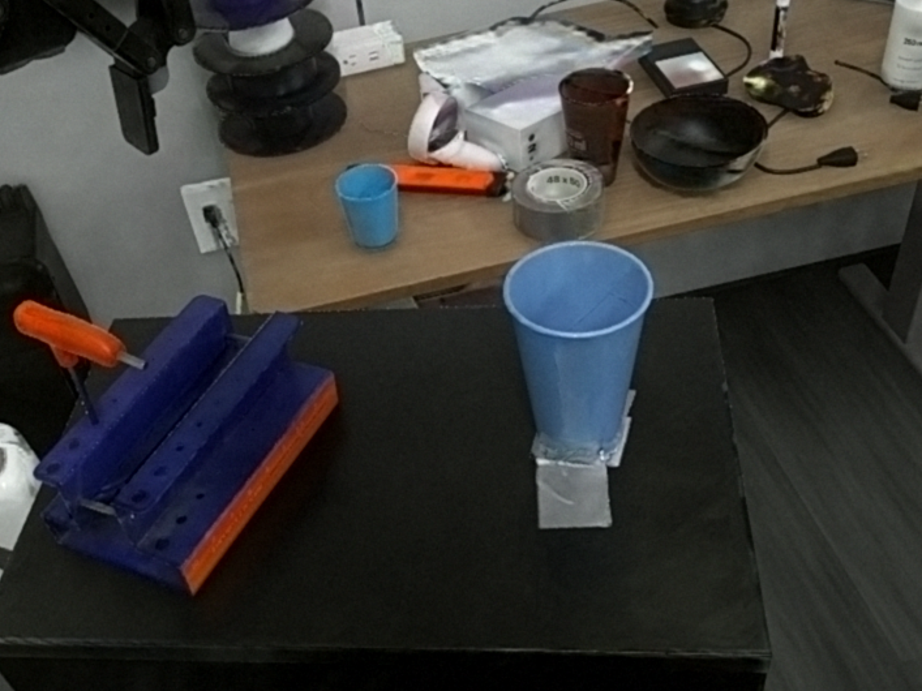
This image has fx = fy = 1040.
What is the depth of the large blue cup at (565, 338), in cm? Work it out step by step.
True span ~ 12.9 cm
Edge pixels: (544, 431), (589, 241)
Span in pixels = sqrt((589 - 544)**2 + (431 - 241)**2) = 195 px
Depth = focal length * true span / span in pixels = 1040 * 12.9 / 195 = 68.8 cm
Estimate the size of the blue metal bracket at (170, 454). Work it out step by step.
True span ~ 21.2 cm
Edge pixels: (94, 557), (278, 311)
Span in pixels = sqrt((278 - 94)**2 + (557 - 311)**2) = 307 px
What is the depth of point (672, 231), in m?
1.298
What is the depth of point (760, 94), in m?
1.439
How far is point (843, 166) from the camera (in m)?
1.316
